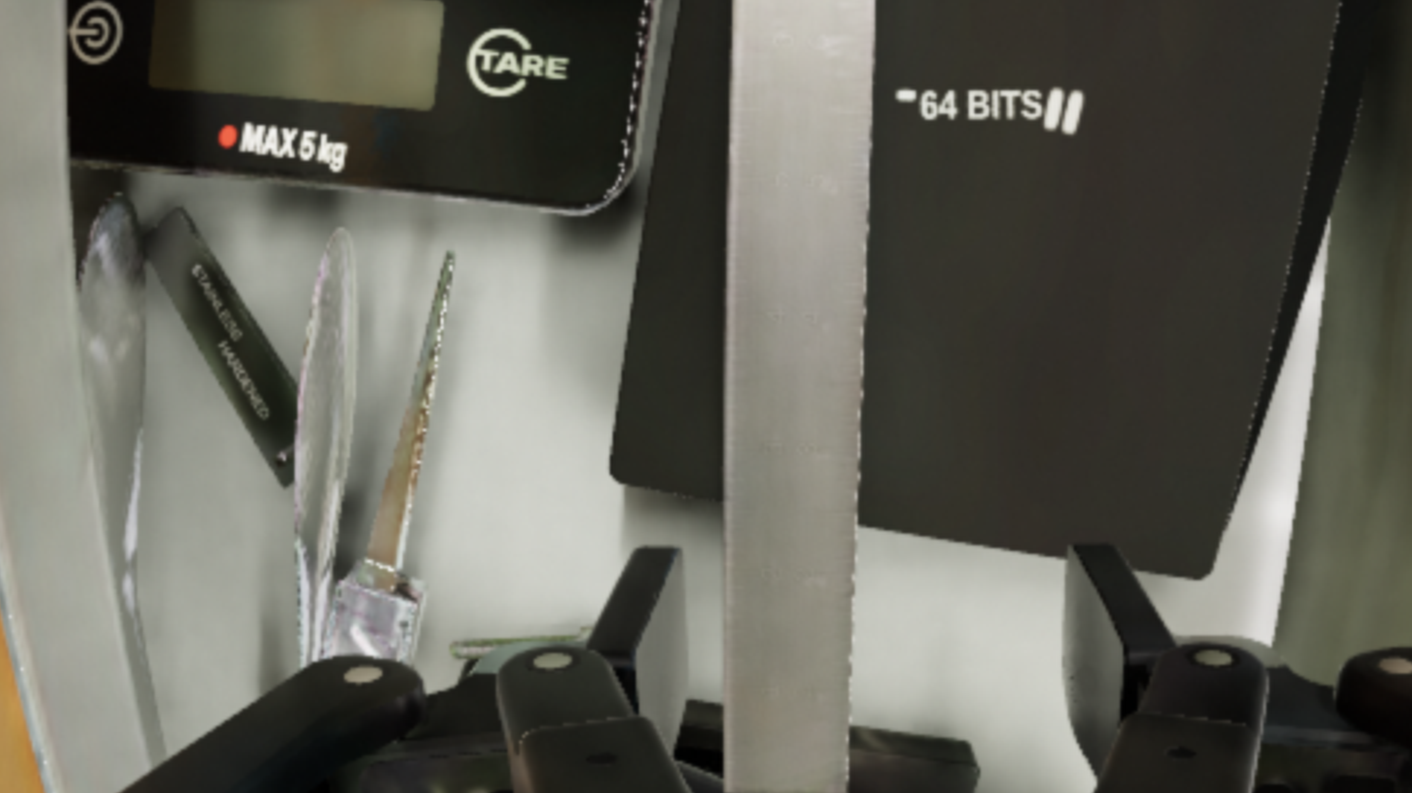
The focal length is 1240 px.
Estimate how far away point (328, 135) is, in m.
0.225
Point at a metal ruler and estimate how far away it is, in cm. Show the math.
Location: (809, 453)
Edges: (729, 63), (872, 68)
Span in pixels = sqrt((872 - 729)^2 + (68 - 63)^2) = 143 px
Real span: about 2.6 cm
Depth = focal length * real span / span in pixels = 1240 * 2.6 / 143 = 22.5 cm
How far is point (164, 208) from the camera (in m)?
0.246
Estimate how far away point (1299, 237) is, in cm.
25.1
